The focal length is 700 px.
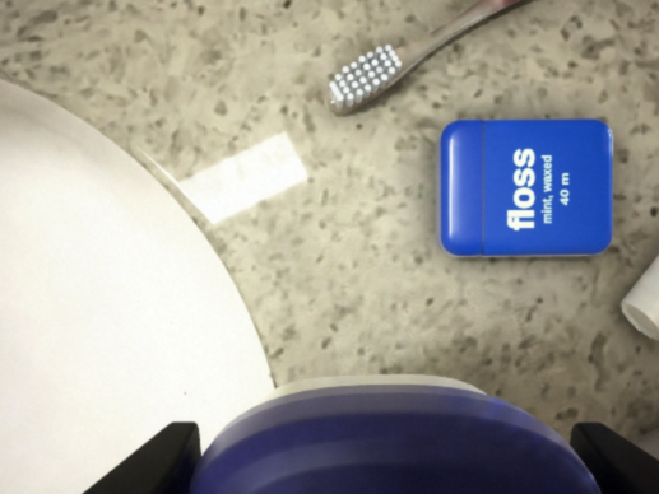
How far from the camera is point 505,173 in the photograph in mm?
207

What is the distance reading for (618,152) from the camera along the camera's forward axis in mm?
223

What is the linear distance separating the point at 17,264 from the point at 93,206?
0.058 metres

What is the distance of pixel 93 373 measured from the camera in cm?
34.9

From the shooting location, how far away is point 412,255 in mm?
223

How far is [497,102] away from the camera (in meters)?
0.224

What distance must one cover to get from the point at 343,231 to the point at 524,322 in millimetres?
65

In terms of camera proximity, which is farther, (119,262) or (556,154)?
(119,262)

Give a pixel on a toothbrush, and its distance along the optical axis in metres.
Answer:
(381, 69), 0.209 metres

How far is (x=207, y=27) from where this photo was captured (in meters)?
0.226

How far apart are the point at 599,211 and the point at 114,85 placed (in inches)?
6.16

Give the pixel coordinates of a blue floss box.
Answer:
(495,181)

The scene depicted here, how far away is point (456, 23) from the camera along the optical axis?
21.8 centimetres

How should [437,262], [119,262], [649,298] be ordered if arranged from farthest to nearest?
[119,262], [437,262], [649,298]

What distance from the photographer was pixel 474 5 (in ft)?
0.715

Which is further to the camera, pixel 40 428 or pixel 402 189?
pixel 40 428

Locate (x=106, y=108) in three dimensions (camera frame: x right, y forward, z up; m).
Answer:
(-0.072, 0.226, 0.044)

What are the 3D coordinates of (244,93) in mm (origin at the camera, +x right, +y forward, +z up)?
(-27, 225, 49)

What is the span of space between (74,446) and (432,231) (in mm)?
227
